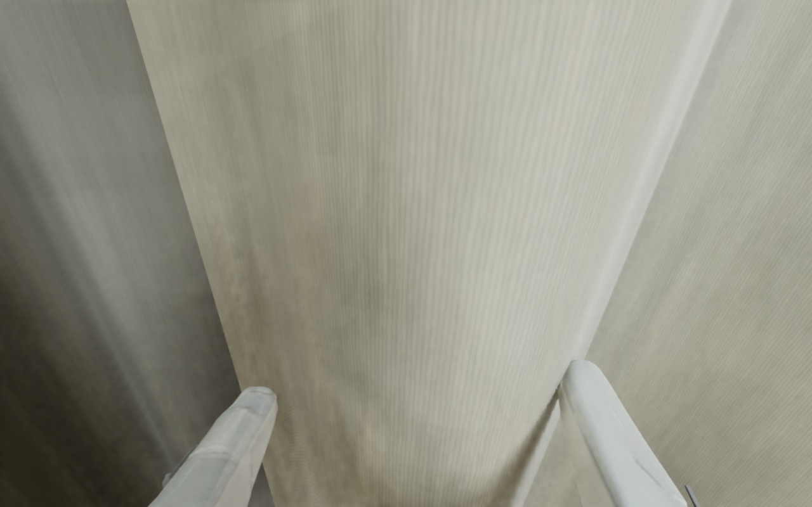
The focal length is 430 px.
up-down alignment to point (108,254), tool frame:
20 millimeters down
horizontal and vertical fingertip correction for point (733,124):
124 millimeters right; 52 millimeters up
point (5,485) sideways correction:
245 millimeters left
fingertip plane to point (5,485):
85 millimeters
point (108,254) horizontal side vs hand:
Left
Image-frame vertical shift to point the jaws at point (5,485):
Down
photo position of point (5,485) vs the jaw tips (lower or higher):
Lower
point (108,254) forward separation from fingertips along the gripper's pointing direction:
120 millimeters
